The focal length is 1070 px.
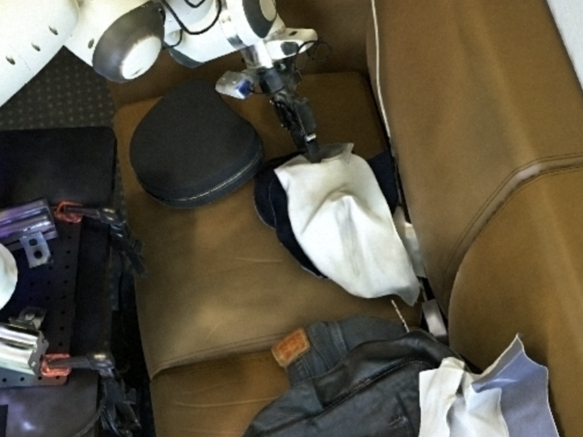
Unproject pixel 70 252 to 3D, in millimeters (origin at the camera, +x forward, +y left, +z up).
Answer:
(1626, 336, -51)

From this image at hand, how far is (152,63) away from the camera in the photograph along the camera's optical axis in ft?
4.579

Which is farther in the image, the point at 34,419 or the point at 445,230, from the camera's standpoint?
the point at 445,230

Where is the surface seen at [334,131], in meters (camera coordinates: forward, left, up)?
(2.071, -0.083, 0.169)

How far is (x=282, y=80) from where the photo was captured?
1.841 m

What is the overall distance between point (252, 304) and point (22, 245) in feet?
1.447

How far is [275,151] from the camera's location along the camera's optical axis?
80.16 inches

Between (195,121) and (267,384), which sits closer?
(267,384)

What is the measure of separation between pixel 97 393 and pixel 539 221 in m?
0.670

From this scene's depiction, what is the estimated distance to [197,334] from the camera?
6.124 feet

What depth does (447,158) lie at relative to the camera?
1697 mm

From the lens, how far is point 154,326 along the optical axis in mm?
1891

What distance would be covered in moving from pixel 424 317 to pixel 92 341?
2.101 feet

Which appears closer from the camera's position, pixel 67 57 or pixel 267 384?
pixel 267 384

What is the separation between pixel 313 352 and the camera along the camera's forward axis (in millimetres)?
1786

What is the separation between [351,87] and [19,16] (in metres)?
0.996

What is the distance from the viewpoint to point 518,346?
4.548 ft
